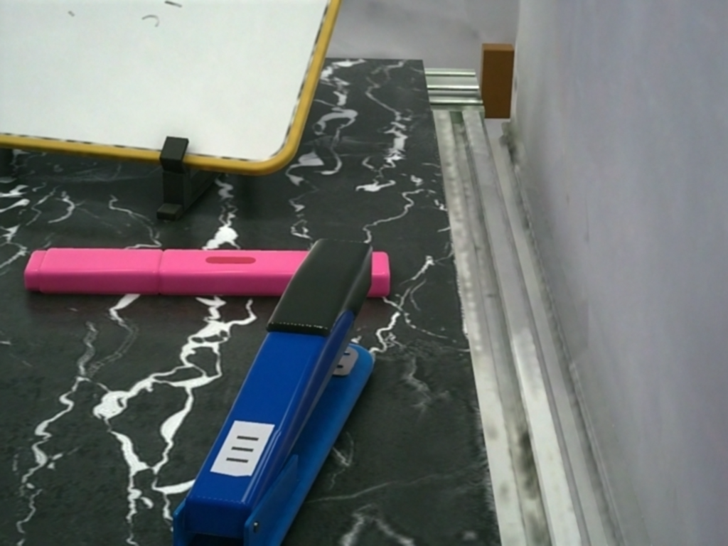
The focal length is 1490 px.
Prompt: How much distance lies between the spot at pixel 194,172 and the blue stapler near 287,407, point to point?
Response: 324 mm.

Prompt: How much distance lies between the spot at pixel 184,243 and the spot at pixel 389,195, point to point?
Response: 119 mm.

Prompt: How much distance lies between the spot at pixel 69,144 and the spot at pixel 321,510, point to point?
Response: 309 mm.

